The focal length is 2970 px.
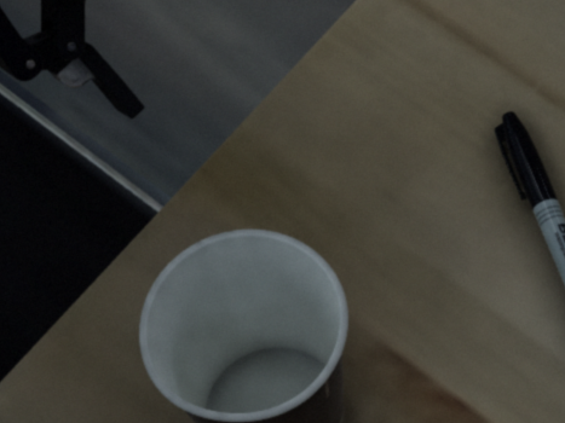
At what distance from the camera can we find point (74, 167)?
7.932 ft

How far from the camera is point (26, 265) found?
7.823 feet

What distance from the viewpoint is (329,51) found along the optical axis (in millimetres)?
1425

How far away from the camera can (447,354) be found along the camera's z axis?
4.421ft

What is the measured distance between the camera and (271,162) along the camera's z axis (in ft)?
4.603

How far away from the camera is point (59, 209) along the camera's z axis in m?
2.402

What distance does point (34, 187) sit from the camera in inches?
95.05

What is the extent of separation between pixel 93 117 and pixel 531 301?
3.674 ft

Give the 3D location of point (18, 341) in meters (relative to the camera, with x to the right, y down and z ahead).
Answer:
(-0.208, 0.103, 2.356)

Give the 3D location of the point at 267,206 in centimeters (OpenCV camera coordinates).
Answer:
(-0.7, -0.3, 139.3)

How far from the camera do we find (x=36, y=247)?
2.390 metres

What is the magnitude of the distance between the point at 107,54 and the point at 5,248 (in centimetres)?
18.9

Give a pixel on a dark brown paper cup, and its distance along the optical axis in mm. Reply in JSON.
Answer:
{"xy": [259, 301], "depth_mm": 1314}
